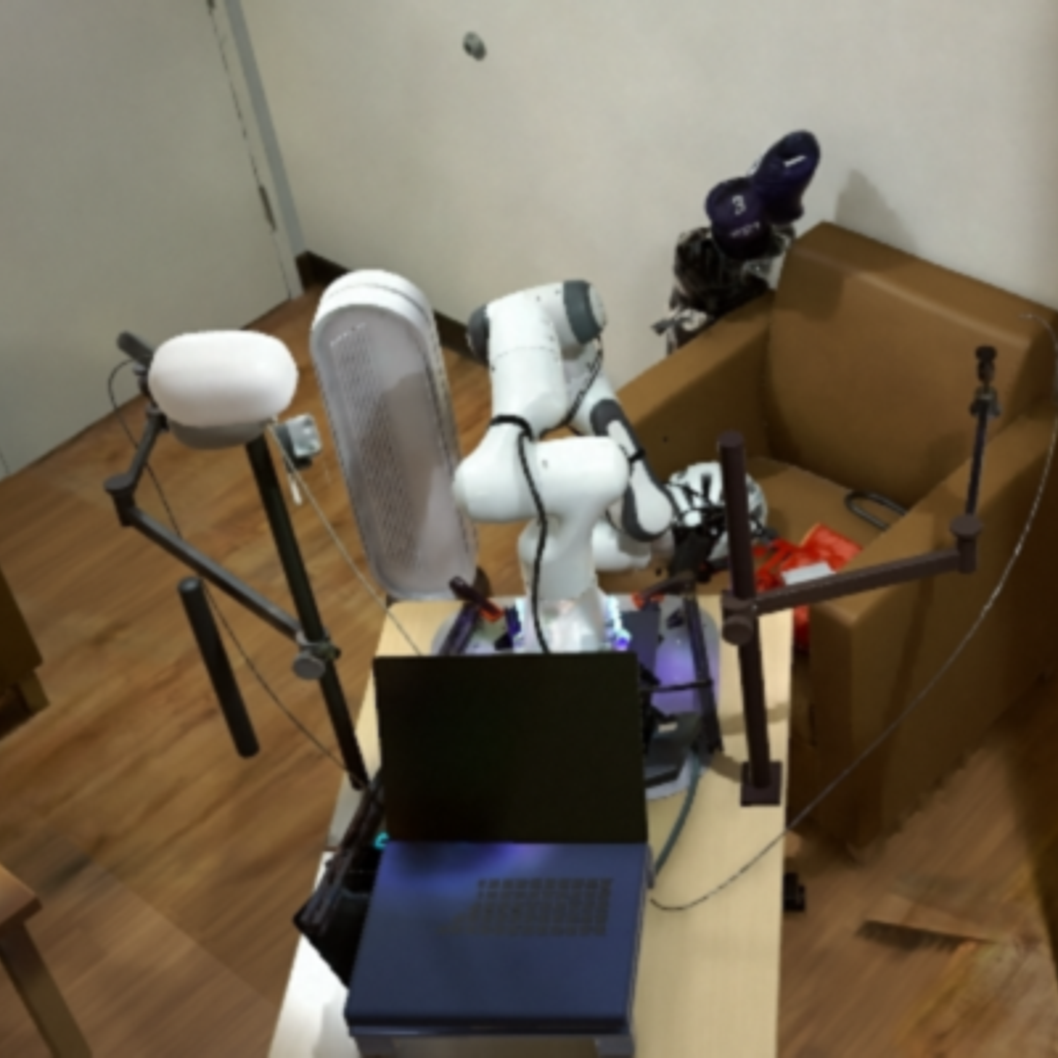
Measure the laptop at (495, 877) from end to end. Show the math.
Physical size ≈ 49.1 cm
Endpoints: (495, 653), (495, 1028)
Size in pixels = 1028 - 653 = 375 px
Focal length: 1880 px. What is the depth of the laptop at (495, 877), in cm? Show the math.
Depth = focal length · physical size / size in pixels = 1880 · 49.1 / 375 = 246.2 cm
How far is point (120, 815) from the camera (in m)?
3.782
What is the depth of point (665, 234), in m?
4.080
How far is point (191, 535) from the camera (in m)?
4.428
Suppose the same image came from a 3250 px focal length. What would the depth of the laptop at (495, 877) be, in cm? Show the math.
Depth = focal length · physical size / size in pixels = 3250 · 49.1 / 375 = 425.5 cm
